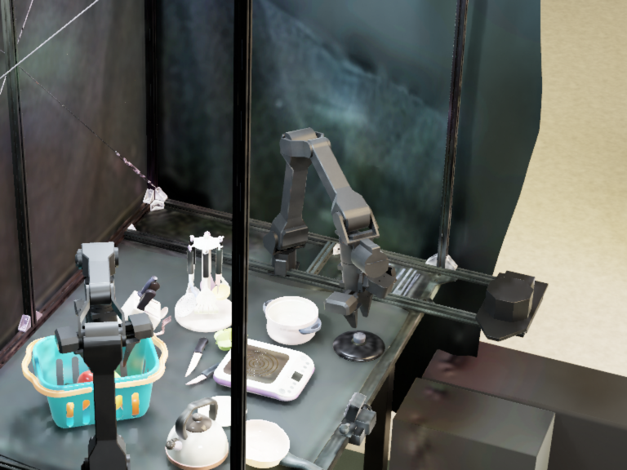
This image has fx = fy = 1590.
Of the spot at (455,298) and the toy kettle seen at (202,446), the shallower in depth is the toy kettle seen at (202,446).
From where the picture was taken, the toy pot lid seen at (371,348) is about 11.3 ft away.
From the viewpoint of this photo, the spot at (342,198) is 10.9 ft away.
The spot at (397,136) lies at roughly 11.9 ft from the camera.
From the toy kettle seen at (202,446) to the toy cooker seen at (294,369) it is 1.1 ft.
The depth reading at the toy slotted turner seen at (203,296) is 11.4 ft.
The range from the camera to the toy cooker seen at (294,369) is 10.9 ft.
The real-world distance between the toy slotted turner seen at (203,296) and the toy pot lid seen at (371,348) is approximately 1.2 ft.
